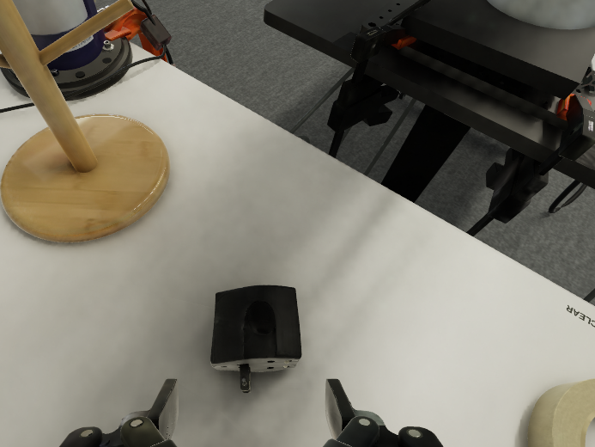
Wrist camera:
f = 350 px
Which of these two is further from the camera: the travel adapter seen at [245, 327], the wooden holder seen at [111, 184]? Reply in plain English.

I'd go with the wooden holder.

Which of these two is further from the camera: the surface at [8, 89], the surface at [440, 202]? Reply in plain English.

I'd go with the surface at [440, 202].

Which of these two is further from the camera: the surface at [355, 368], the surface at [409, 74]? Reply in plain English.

I'd go with the surface at [409, 74].

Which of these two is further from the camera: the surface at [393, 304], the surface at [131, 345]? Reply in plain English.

I'd go with the surface at [393, 304].

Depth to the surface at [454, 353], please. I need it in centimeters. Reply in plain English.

I'd say 29.7 cm.

